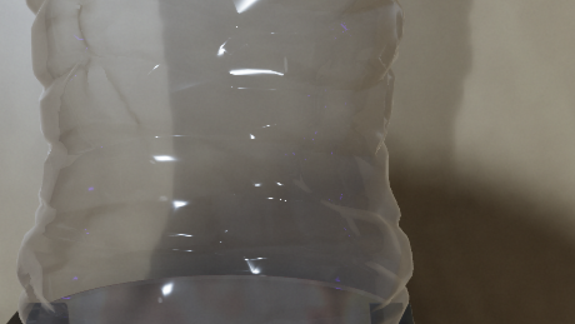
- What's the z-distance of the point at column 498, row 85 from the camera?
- Approx. 19.5 cm.
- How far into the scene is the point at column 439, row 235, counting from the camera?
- Approx. 19.7 cm.
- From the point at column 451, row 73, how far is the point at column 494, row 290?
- Approx. 5.0 cm.
